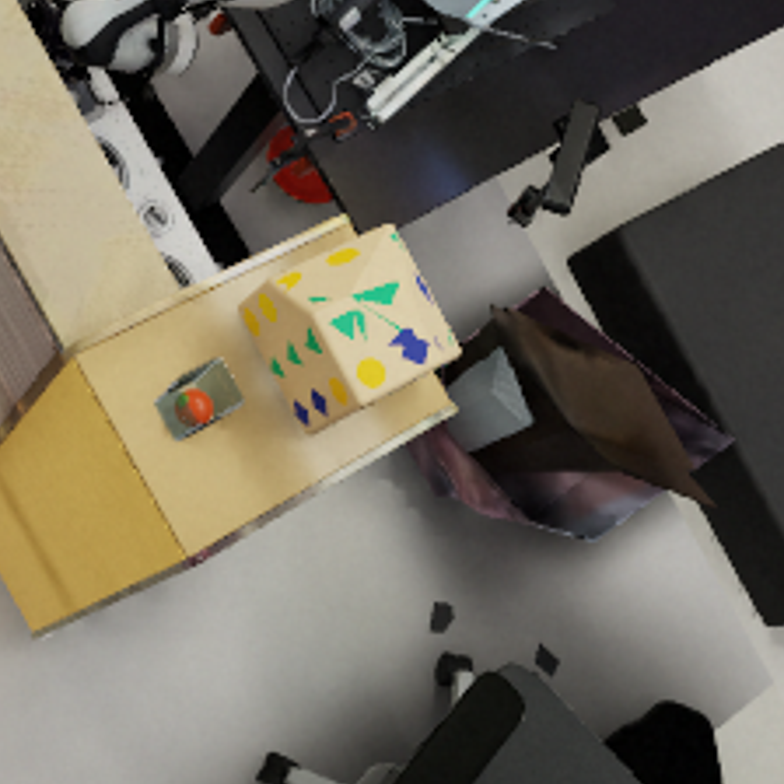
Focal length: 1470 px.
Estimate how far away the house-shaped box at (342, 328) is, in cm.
170.8
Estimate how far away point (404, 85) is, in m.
2.248
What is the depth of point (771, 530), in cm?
300.2
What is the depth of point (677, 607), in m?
3.086
